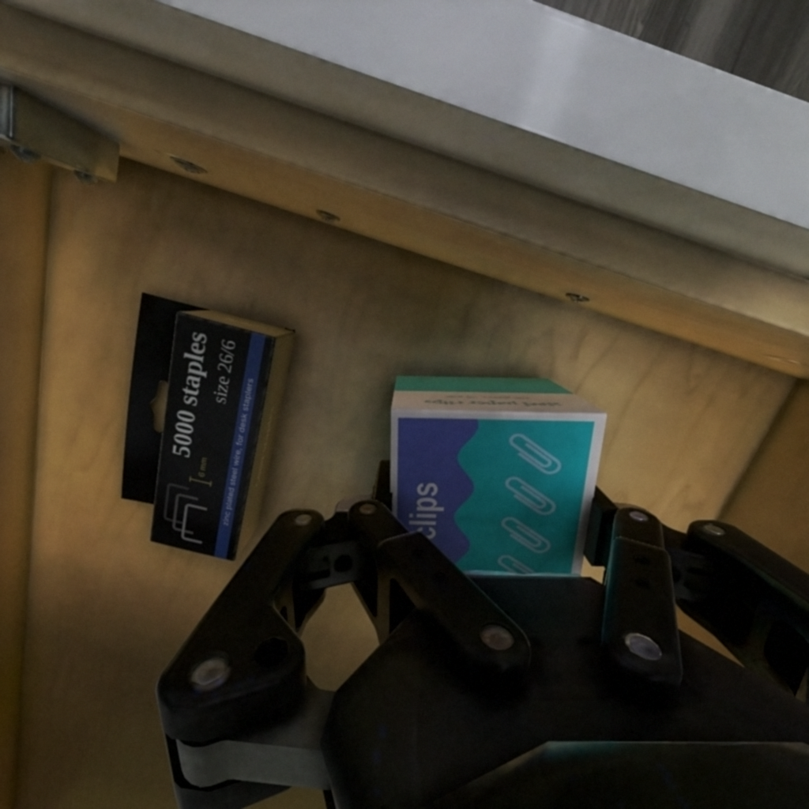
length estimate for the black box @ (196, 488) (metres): 0.111
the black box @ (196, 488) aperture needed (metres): 0.076
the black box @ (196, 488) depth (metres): 0.171
